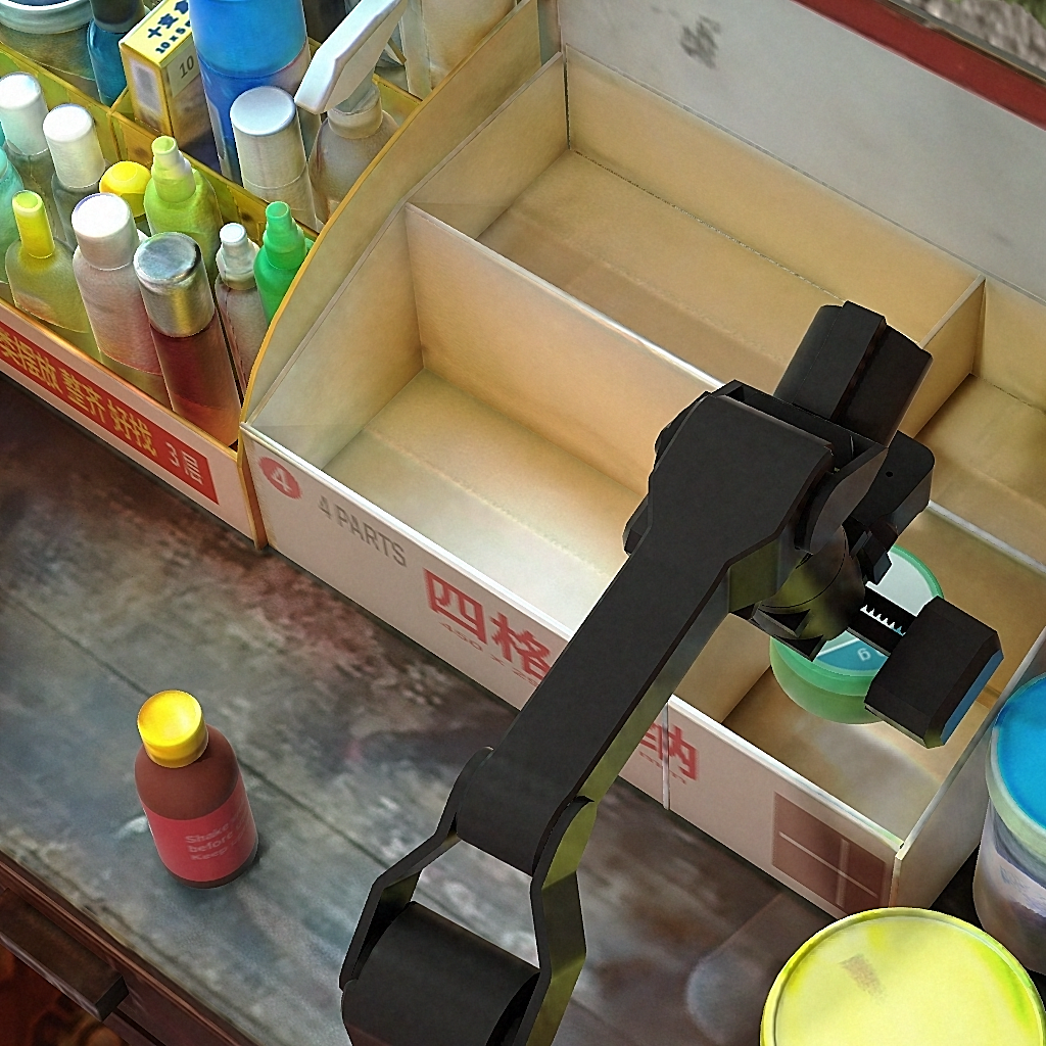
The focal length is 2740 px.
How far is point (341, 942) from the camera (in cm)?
151.9
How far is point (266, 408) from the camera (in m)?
1.576
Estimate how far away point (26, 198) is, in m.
1.623
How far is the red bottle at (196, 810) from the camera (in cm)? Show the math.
Physical span ≈ 5.6 cm
Edge pixels: (149, 825), (247, 794)
Span in the image = √((247 - 149)² + (825 - 794)²) = 103 px
Depth = focal length · physical span / span in the image = 2740 · 5.6 / 103 = 149.0 cm
